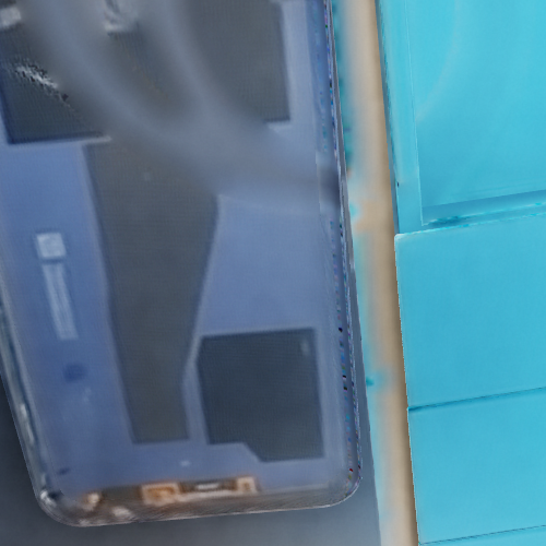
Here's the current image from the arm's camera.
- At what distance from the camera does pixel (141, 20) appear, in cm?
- 15.8 centimetres
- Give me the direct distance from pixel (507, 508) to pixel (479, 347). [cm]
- 4.6 centimetres
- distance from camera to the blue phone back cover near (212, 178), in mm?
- 169 millimetres
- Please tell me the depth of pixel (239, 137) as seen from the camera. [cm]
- 16.6 centimetres
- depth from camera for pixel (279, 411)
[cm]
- 19.0 centimetres
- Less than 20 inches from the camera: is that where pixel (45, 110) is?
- yep
